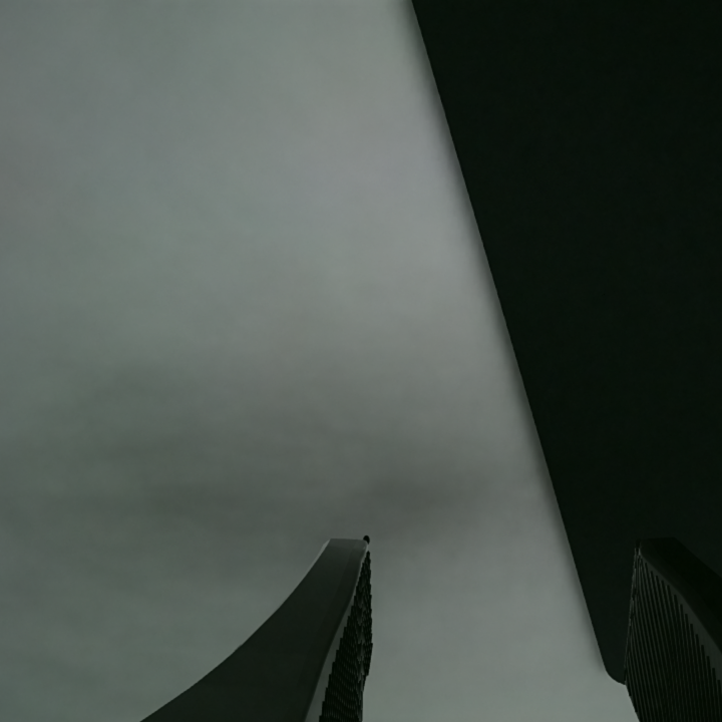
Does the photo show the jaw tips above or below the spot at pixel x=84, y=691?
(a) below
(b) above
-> b
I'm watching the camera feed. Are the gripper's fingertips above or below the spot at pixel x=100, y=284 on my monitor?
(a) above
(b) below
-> b
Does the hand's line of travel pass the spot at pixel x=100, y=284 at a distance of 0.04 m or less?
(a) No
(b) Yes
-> a
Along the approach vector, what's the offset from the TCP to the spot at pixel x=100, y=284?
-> 0.006 m
